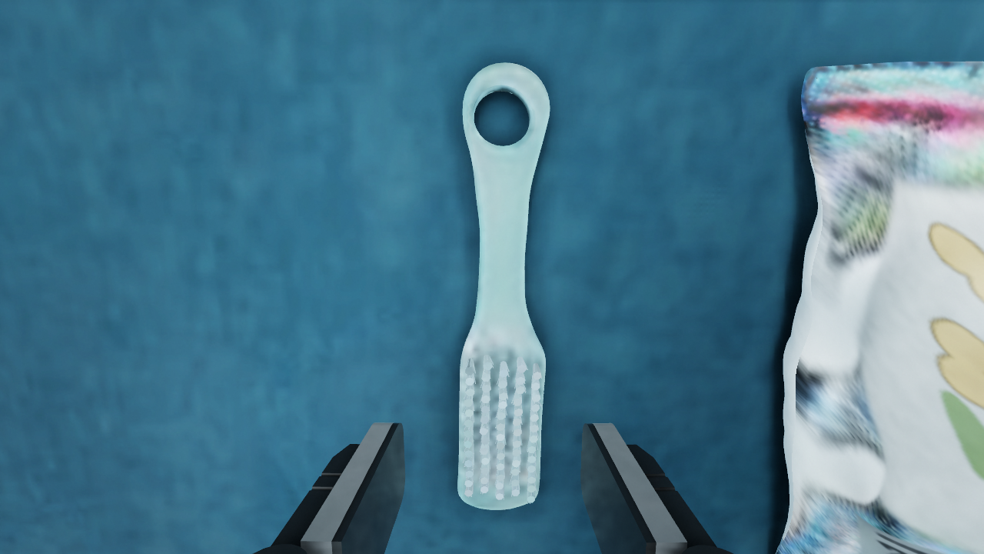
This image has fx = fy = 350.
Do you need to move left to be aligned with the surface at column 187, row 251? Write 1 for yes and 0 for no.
1

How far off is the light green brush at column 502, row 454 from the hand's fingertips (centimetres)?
About 3.9 centimetres

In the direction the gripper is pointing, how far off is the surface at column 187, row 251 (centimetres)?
About 4.7 centimetres

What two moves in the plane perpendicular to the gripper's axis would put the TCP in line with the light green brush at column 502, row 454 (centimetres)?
Right: 0.3 centimetres, down: 2.0 centimetres

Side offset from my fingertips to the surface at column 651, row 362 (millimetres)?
Right: 61 millimetres

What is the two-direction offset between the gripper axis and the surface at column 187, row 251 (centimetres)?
Left: 11.1 centimetres, up: 5.1 centimetres

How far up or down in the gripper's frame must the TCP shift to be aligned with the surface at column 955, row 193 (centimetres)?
Up: 6.9 centimetres

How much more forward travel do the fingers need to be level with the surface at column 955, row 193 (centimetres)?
About 1.2 centimetres

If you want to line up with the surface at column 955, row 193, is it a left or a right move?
Right

